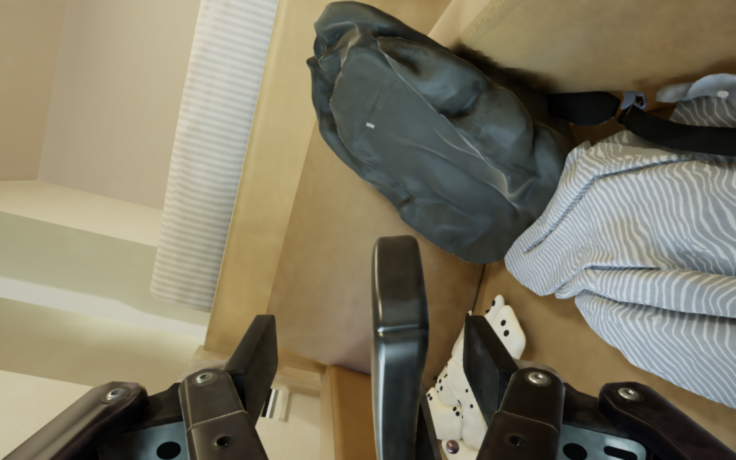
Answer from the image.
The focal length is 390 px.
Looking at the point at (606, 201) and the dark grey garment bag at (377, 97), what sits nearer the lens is the point at (606, 201).
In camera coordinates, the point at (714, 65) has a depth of 37 centimetres.
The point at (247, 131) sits 98 centimetres from the camera.
